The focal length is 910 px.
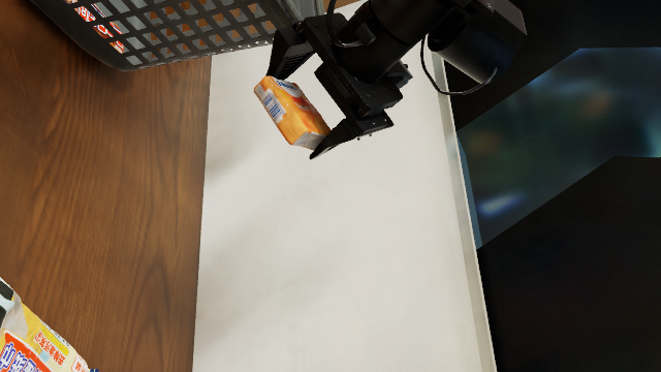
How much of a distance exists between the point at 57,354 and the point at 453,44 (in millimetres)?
455

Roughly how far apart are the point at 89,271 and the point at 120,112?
0.845 feet

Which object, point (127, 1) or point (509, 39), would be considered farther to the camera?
point (127, 1)

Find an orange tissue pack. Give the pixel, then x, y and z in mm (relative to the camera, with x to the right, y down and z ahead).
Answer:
(304, 119), at (-24, -61, 826)

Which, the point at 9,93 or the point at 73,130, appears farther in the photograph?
the point at 73,130

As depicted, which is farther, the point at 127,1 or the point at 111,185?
the point at 111,185

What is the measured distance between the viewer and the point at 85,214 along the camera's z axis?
3.372 ft

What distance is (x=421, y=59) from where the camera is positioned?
78.6 cm

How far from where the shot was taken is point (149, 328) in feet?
3.60

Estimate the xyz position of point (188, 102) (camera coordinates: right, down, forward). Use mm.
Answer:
(-220, -129, 1405)

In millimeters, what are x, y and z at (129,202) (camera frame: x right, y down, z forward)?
(-251, 20, 1136)

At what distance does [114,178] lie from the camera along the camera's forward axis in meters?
1.11

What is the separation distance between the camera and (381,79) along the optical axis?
829 mm

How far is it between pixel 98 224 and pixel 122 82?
0.790 feet

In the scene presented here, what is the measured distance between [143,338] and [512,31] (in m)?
0.58

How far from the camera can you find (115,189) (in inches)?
43.68

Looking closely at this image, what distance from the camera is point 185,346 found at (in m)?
1.18

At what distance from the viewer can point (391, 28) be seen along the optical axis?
762mm
